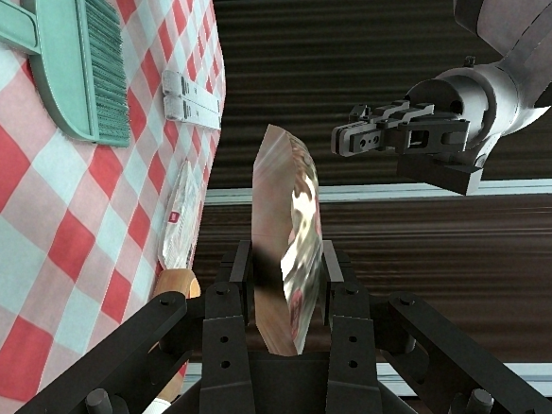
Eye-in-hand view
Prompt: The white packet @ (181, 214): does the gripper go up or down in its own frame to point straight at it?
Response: Down

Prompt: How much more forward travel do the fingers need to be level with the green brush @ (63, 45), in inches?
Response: Approx. 4.9 inches

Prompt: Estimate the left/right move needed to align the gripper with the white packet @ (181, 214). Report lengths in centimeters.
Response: 12.9 centimeters left

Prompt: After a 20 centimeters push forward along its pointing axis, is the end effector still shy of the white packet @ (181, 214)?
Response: Yes

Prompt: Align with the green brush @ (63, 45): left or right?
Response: Left

